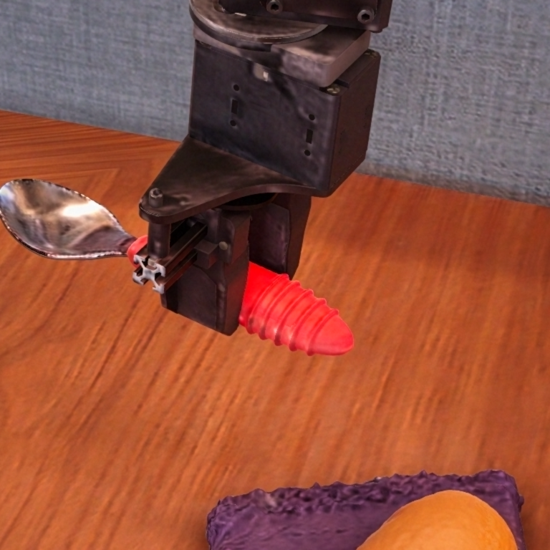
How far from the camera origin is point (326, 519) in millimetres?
614

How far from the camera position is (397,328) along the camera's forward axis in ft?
2.358

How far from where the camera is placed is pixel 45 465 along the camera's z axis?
2.159ft

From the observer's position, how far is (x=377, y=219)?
30.49 inches

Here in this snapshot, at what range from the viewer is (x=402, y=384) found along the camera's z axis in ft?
2.274

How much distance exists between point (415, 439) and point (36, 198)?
0.520 feet

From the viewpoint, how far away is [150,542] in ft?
2.064

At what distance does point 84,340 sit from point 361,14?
0.803 feet

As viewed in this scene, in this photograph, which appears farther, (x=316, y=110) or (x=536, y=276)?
(x=536, y=276)

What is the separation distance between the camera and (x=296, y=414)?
26.77 inches

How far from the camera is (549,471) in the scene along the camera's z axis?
65.7 centimetres

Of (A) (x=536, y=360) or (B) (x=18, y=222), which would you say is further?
(A) (x=536, y=360)

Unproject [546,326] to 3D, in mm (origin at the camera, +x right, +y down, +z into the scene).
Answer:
(103, 20, 720)

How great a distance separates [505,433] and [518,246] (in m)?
0.112

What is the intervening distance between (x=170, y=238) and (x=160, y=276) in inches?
0.48

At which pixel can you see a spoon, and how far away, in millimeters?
(77,228), 625 millimeters

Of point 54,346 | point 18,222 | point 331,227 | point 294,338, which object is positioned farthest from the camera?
point 331,227

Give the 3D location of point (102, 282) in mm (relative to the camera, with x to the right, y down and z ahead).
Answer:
(-67, 3, 740)
